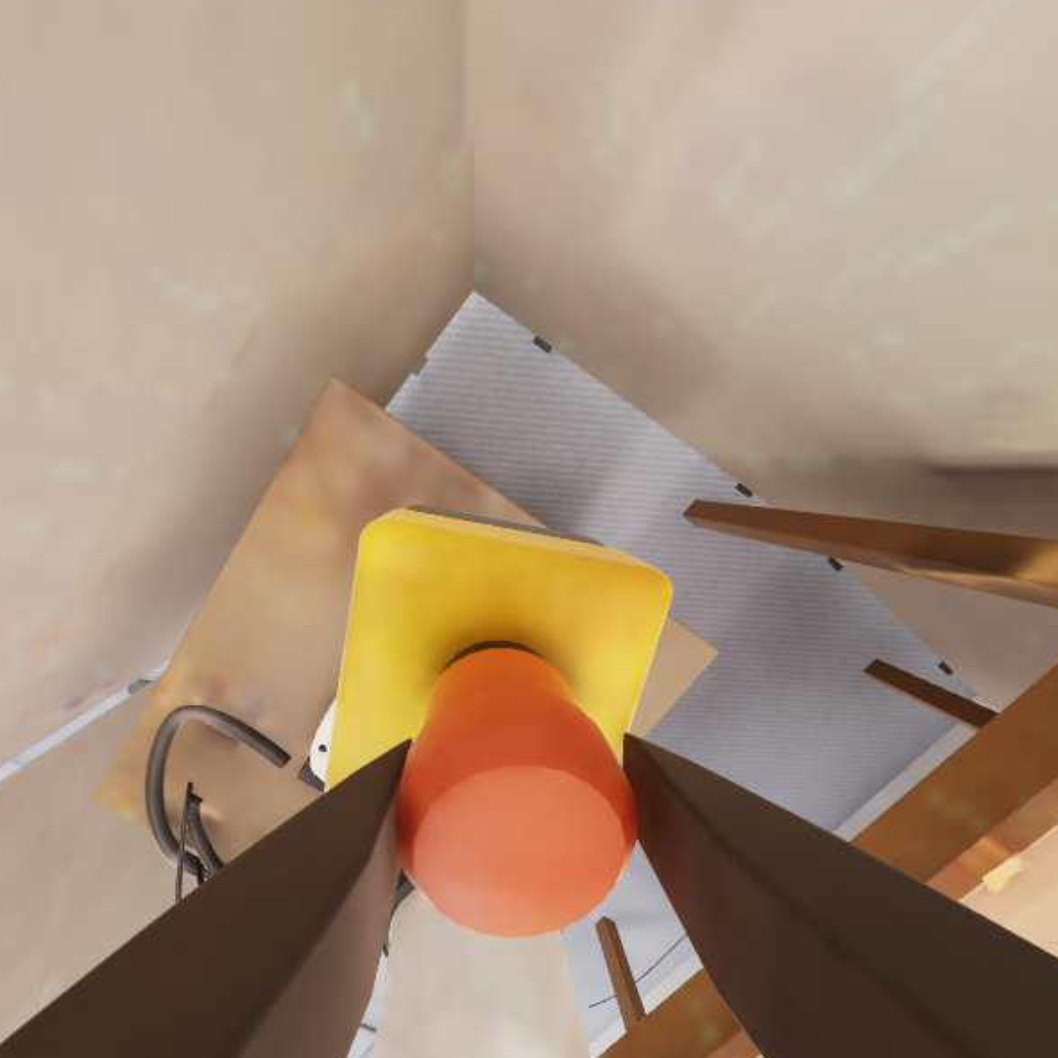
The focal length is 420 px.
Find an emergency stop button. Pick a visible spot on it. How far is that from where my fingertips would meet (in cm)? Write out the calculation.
Where the fingertips would meet: at (507, 771), depth ≈ 7.9 cm
Emergency stop button: at (548, 631), depth ≈ 9.6 cm
Forward = object depth − fingertip depth = 9.6 − 7.9 = 1.7 cm
Right of the fingertips ≈ 1.1 cm
Down from the fingertips ≈ -2.4 cm
Distance = √(forward² + right² + down²) = √(1.7² + 1.1² + (-2.4)²) = 3.1 cm
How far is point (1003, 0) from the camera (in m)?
0.187
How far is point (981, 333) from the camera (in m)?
0.323
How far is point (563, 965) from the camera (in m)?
0.232
